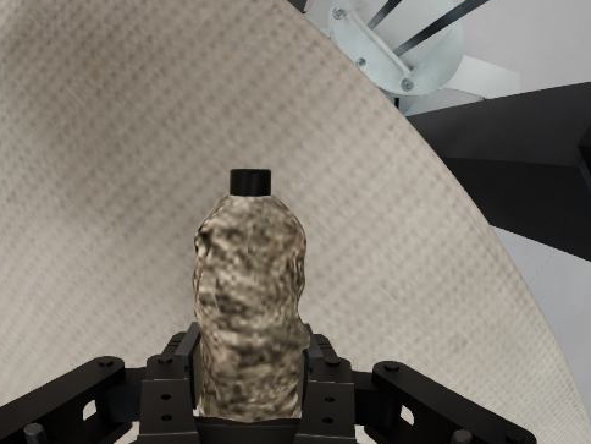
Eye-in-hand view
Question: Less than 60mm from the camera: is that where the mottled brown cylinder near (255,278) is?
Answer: no

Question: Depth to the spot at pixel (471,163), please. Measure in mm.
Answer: It's 430mm away.

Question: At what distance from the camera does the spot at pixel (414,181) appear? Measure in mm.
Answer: The depth is 228mm.

